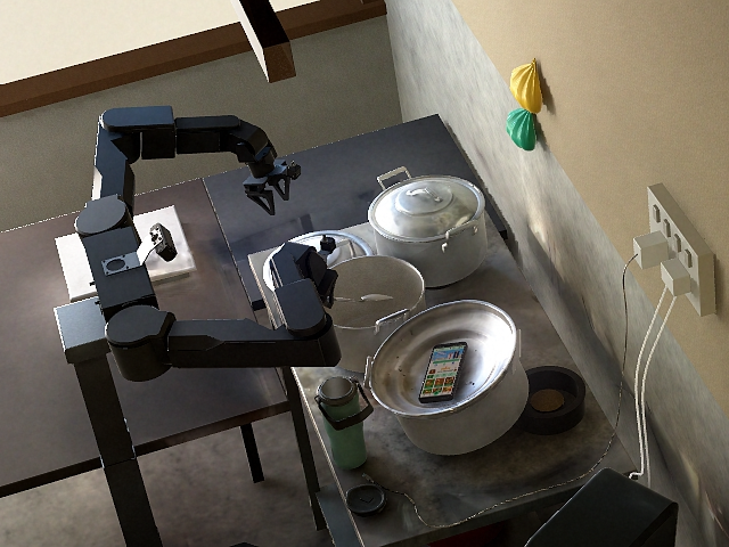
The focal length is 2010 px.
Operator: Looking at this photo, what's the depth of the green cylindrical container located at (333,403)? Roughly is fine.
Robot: 4.2 m
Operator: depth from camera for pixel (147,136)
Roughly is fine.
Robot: 4.6 m
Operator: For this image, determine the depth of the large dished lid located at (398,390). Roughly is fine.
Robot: 4.3 m
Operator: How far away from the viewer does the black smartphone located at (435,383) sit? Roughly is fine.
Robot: 4.3 m
